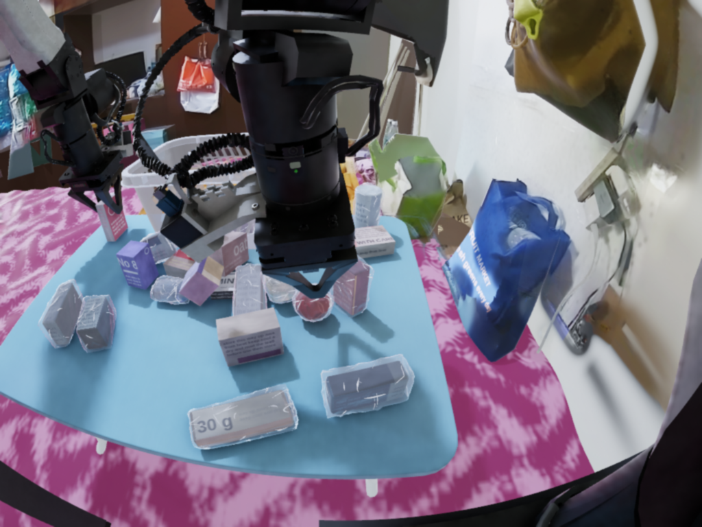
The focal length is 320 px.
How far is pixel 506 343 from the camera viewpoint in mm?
599

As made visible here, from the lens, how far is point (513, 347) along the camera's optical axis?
1.970ft

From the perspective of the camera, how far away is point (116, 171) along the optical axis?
1.258 feet

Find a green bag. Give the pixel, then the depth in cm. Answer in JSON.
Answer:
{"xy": [421, 182], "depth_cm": 89.1}

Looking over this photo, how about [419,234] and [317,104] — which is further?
[419,234]

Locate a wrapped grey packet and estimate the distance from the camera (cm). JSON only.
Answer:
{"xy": [234, 413], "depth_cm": 22.9}

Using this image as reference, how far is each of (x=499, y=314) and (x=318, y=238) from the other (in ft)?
1.74

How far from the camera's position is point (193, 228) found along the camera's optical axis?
0.22 meters

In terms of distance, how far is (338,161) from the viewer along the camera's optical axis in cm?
20.9

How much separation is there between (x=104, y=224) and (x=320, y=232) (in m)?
0.45

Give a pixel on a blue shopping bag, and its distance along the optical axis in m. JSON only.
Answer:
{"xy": [511, 229], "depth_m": 0.624}

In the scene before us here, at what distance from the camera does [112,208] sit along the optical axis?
0.41 m

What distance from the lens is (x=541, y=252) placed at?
1.895 feet

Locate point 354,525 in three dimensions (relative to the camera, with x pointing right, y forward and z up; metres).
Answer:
(0.001, 0.095, -0.100)

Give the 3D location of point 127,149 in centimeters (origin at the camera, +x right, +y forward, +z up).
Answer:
(-38.5, 44.2, 19.6)

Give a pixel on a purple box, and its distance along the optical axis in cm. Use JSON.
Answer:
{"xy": [136, 263], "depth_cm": 33.8}

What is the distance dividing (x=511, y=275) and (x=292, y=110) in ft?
1.77

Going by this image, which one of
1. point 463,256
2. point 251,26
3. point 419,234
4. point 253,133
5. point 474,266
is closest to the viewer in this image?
point 251,26

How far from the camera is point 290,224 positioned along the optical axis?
0.21 m

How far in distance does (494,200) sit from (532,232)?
0.450ft

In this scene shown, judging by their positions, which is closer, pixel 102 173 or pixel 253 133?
pixel 253 133
